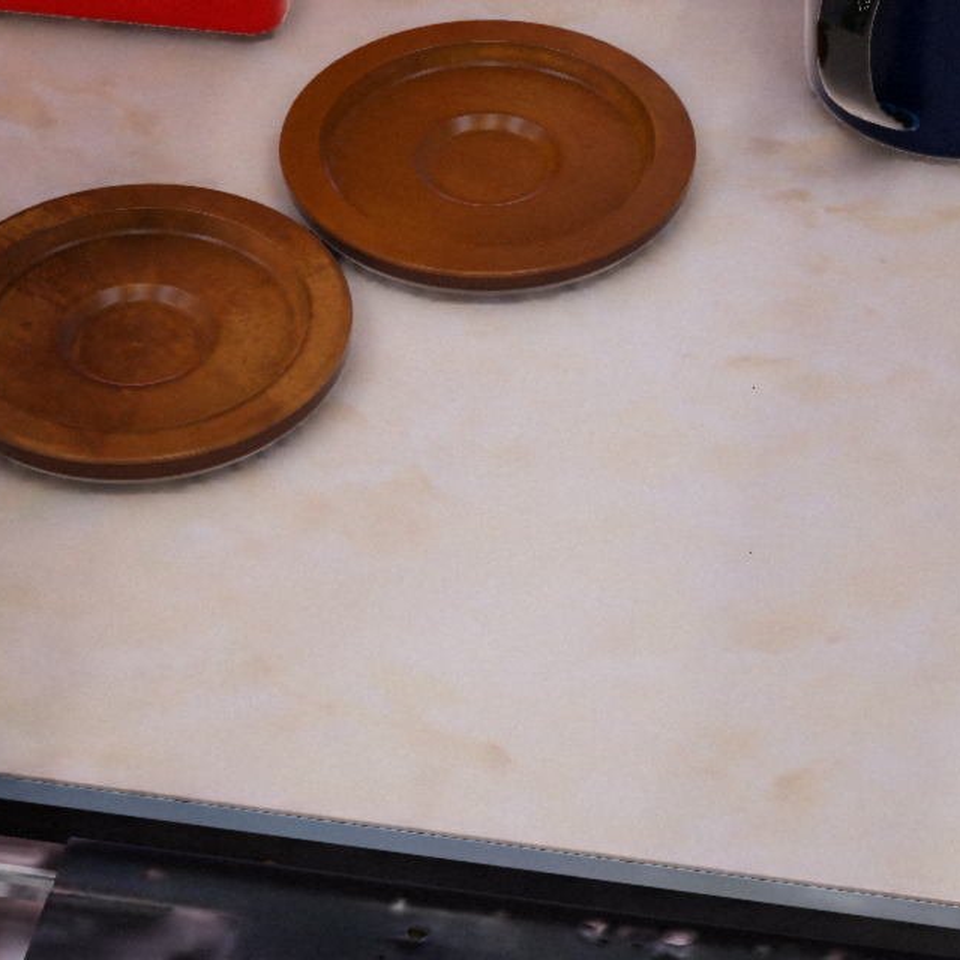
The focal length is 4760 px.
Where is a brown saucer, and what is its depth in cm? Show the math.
Position in the image: (464, 116)
Edges: (279, 157), (696, 157)
Apparent size = 696 − 279 = 417 px
Real size ≈ 11.2 cm
Distance = focal length × real size / apparent size = 4760 × 11.2 / 417 = 127.8 cm
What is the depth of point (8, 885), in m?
1.113
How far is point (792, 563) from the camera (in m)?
1.179
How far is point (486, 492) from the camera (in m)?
1.201
